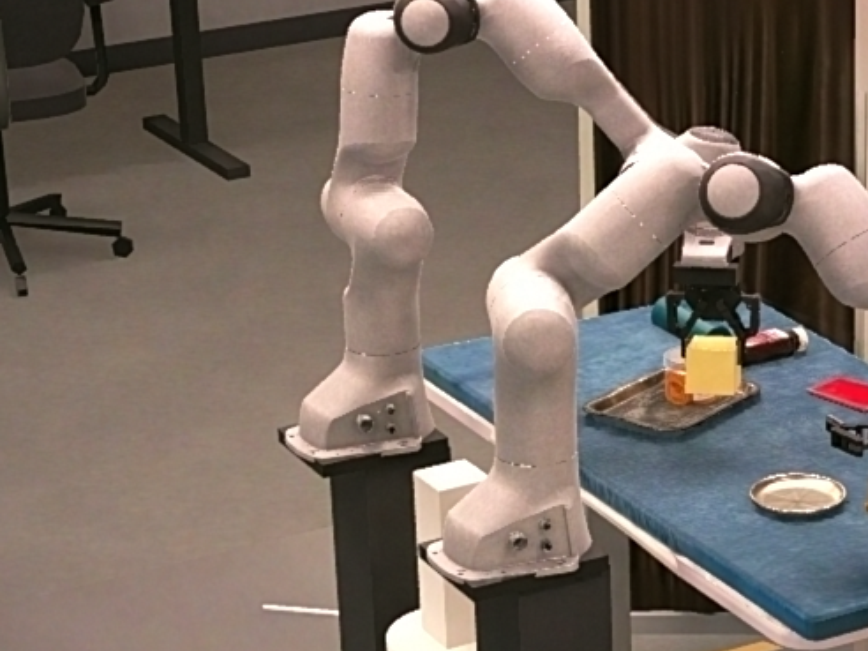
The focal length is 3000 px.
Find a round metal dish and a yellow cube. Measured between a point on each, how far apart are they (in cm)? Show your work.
Round metal dish: at (768, 494), depth: about 424.0 cm
Yellow cube: at (710, 374), depth: about 432.8 cm
Difference across the image: about 18.9 cm
Depth difference = 432.8 - 424.0 = 8.8 cm
Total distance = sqrt(difference across the image^2 + depth difference^2) = sqrt(18.9^2 + 8.8^2) = 20.8 cm
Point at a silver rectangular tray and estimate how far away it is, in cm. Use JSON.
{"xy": [651, 413], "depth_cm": 454.7}
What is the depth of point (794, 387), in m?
4.638
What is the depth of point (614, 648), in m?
5.073
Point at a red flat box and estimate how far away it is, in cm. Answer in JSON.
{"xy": [844, 392], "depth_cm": 459.1}
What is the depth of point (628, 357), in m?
4.785
